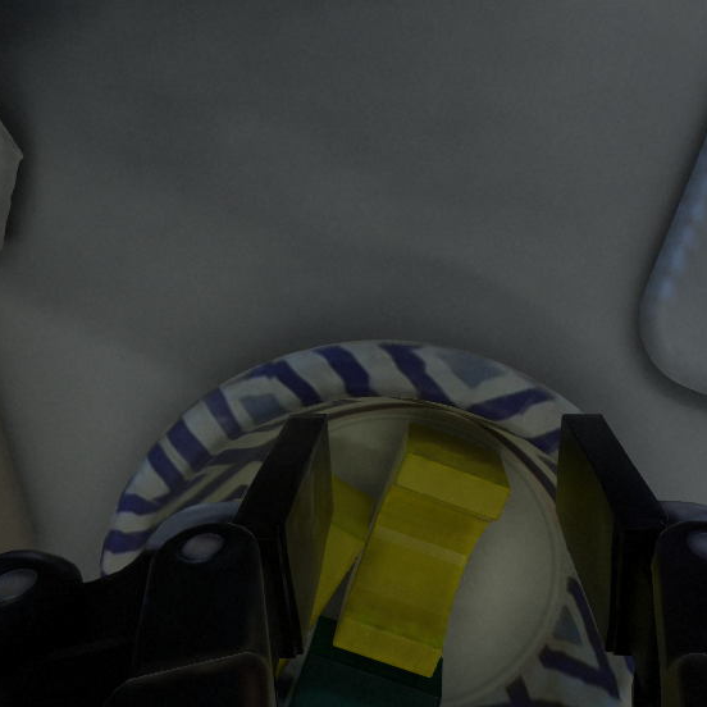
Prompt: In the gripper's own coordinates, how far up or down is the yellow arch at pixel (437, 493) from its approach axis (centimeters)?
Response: down by 3

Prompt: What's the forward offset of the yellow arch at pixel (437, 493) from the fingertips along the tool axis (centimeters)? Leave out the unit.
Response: 3

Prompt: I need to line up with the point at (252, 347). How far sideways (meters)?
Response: left by 0.05

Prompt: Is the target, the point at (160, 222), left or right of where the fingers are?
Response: left

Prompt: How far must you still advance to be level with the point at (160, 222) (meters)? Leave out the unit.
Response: 0.07

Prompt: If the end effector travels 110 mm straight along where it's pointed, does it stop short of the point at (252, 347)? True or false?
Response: False.

